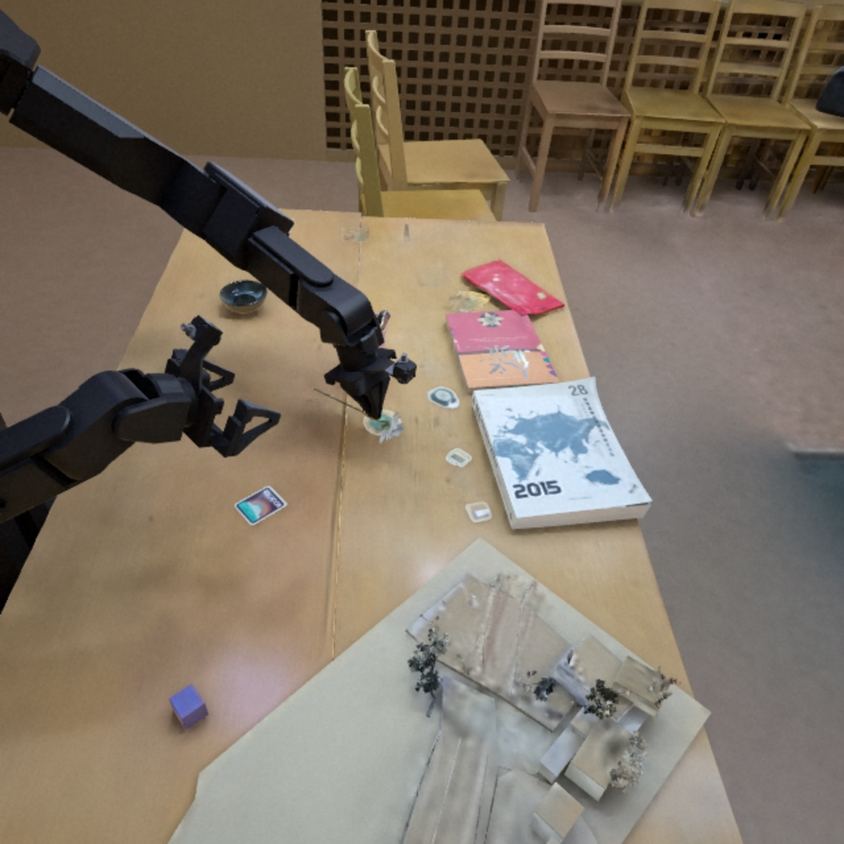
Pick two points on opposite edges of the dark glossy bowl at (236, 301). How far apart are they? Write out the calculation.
Physical size ≈ 8.7 cm
Opposite edges: (220, 296), (266, 296)
Size in pixels = 266 - 220 = 46 px
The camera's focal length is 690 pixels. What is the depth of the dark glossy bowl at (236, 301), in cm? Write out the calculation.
Distance = focal length * physical size / size in pixels = 690 * 8.7 / 46 = 130.5 cm
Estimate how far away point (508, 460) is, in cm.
104.9
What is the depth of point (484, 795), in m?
0.713
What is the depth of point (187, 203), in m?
1.077
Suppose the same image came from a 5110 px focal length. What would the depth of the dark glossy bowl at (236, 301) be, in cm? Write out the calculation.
Distance = focal length * physical size / size in pixels = 5110 * 8.7 / 46 = 966.5 cm
